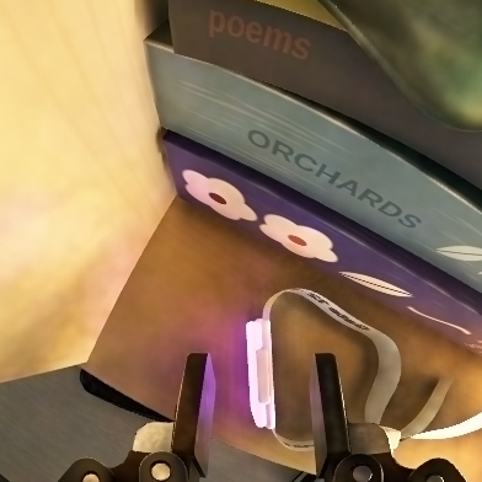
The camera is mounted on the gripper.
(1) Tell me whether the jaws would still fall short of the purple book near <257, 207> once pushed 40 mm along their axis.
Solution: No
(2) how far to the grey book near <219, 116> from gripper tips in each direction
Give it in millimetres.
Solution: Left by 10 mm; up by 82 mm; forward by 8 mm
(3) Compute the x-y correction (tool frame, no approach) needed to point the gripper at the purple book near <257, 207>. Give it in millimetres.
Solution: Left by 1 mm; up by 50 mm
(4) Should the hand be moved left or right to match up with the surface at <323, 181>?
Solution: Right
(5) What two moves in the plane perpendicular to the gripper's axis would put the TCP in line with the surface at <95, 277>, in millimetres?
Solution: Left by 55 mm; up by 34 mm
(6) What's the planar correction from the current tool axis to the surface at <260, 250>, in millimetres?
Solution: Left by 1 mm; up by 19 mm
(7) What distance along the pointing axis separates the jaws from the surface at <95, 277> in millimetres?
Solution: 7 mm
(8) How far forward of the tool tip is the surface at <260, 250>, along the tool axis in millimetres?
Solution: 51 mm
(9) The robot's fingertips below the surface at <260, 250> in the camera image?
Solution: Yes
